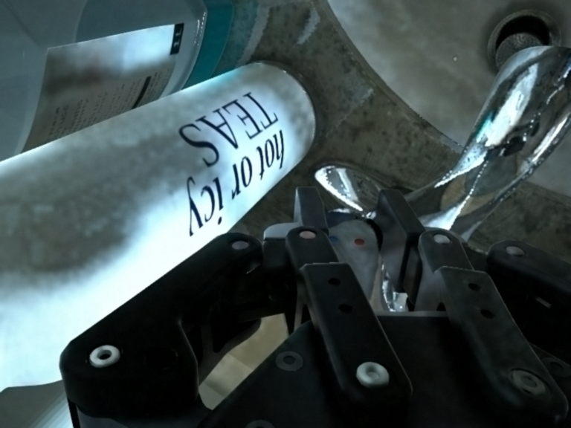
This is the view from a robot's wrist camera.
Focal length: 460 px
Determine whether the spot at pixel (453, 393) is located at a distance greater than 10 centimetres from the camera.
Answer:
No.
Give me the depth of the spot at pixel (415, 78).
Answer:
Approx. 34.6 centimetres.
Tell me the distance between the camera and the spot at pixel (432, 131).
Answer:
Approx. 29.1 centimetres.
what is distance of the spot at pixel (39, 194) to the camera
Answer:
Approx. 13.5 centimetres.
